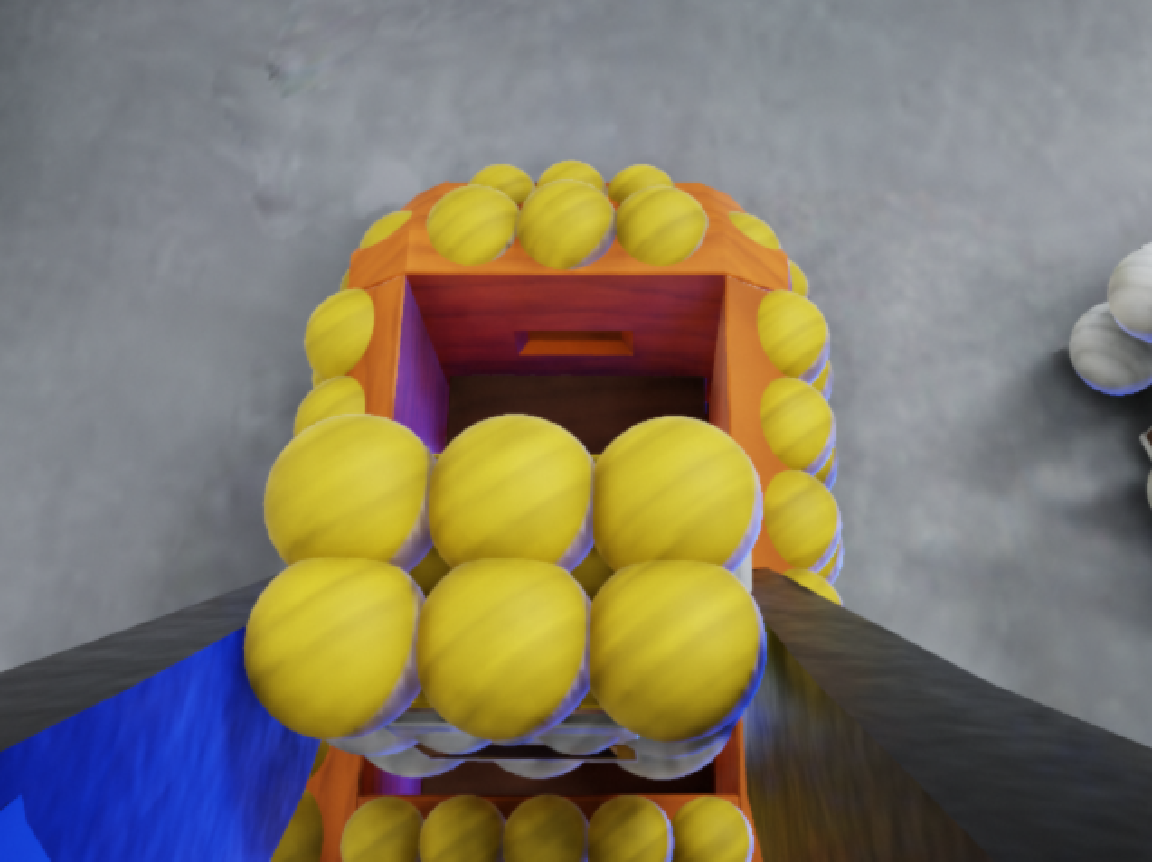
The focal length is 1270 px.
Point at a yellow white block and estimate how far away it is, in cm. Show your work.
Pixel: (581, 593)
Opposite edges: (260, 596), (751, 596)
Span in the image = 751 - 260 = 491 px
True span ≈ 3.6 cm
Depth = focal length * true span / span in the image = 1270 * 3.6 / 491 = 9.3 cm
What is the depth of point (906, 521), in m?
0.198
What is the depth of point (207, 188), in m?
0.221
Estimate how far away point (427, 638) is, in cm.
9.1
